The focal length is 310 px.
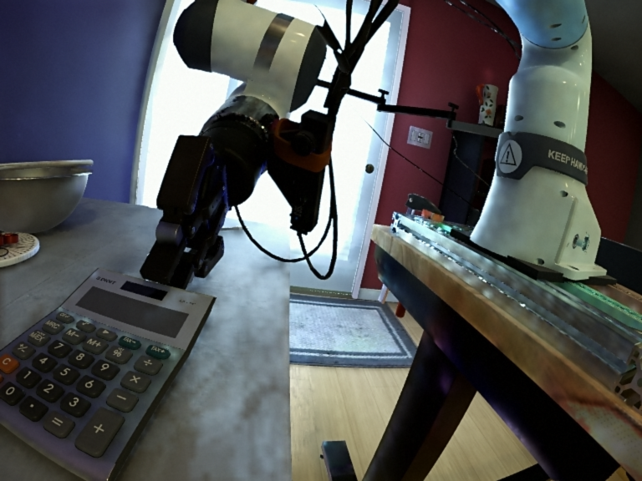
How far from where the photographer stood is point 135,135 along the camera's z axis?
77.1cm

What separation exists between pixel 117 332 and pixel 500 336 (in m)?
0.31

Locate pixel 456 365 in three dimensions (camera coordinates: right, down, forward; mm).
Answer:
(155, 144, 319)

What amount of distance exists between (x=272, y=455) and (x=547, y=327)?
0.23m

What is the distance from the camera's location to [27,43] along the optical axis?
26.2cm

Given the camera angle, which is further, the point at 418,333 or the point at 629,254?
the point at 418,333

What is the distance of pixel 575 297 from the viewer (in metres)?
0.21

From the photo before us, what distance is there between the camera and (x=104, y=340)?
14.1cm

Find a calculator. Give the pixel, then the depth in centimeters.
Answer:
(124,352), 13.5 centimeters

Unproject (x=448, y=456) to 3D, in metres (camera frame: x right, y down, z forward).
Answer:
(0.459, 0.778, 0.878)

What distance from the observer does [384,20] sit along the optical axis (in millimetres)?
158

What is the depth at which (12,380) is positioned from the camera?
8.8 cm

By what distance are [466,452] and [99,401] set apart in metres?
1.24

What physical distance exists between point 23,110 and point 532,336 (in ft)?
2.39

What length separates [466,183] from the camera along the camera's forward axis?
1.76m

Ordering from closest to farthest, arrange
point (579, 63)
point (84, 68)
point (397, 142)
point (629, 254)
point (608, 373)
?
1. point (608, 373)
2. point (579, 63)
3. point (84, 68)
4. point (629, 254)
5. point (397, 142)

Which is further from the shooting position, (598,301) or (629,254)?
(629,254)

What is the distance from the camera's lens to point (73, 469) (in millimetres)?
68
